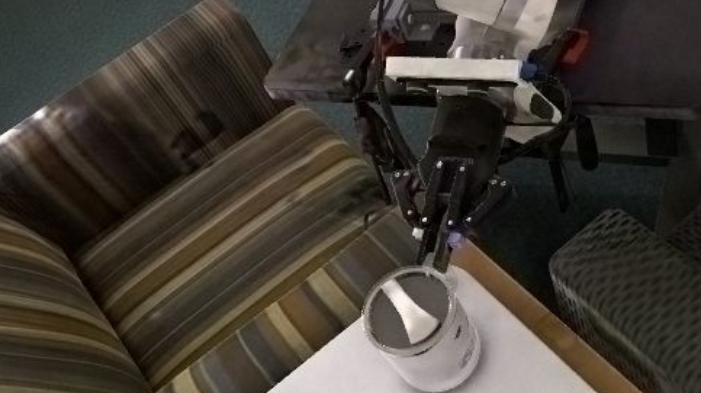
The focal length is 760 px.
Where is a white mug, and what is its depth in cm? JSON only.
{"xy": [430, 367], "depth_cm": 70.5}
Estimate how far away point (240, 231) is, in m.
1.308
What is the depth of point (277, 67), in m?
1.062
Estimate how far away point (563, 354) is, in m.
0.787
